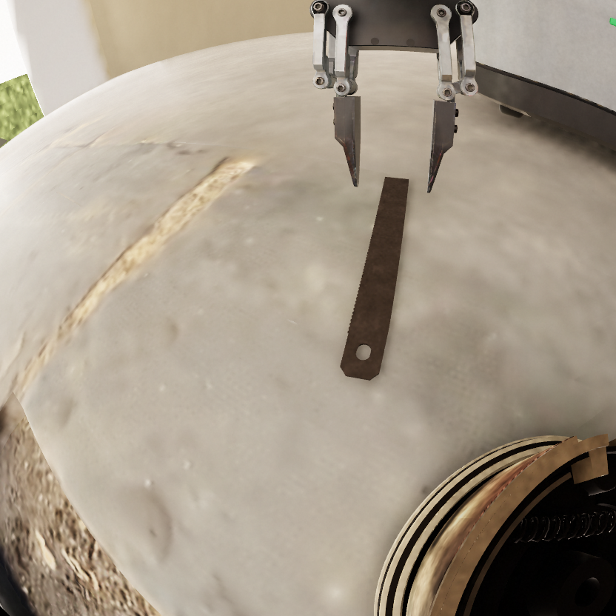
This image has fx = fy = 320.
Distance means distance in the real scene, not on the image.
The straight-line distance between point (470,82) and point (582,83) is 29.5cm.
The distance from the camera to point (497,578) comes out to 6.3cm.
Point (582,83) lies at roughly 20.3cm from the camera.
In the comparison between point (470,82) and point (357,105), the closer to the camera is point (470,82).
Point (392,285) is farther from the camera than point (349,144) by 4.0cm.
